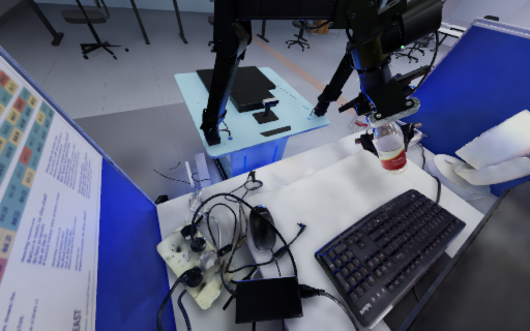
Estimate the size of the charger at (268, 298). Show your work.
Real span ≈ 12.3 cm
Edges: (236, 302), (300, 296)
Span in pixels = √((300 − 236)² + (302 − 296)²) = 64 px
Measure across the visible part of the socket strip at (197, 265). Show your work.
Real span ≈ 18.3 cm
Edges: (172, 232), (219, 293)
Span in pixels = √((219 − 172)² + (293 − 232)²) = 77 px
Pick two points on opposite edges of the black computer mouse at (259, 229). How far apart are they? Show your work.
Real span ≈ 5.1 cm
Edges: (250, 232), (271, 227)
Span in pixels = √((271 − 250)² + (232 − 227)²) = 22 px
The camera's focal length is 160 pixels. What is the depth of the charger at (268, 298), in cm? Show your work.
Distance from the camera = focal length × real span / span in pixels = 160 × 12.3 / 64 = 30.8 cm
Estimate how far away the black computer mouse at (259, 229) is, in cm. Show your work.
Distance from the camera = focal length × real span / span in pixels = 160 × 5.1 / 22 = 37.1 cm
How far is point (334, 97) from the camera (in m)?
0.776
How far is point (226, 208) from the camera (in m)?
0.490
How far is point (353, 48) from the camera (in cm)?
29.1
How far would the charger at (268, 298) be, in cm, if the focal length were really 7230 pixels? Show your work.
Distance from the camera = focal length × real span / span in pixels = 7230 × 12.3 / 64 = 1389.5 cm
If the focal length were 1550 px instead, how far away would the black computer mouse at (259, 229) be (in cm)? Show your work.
Distance from the camera = focal length × real span / span in pixels = 1550 × 5.1 / 22 = 359.3 cm
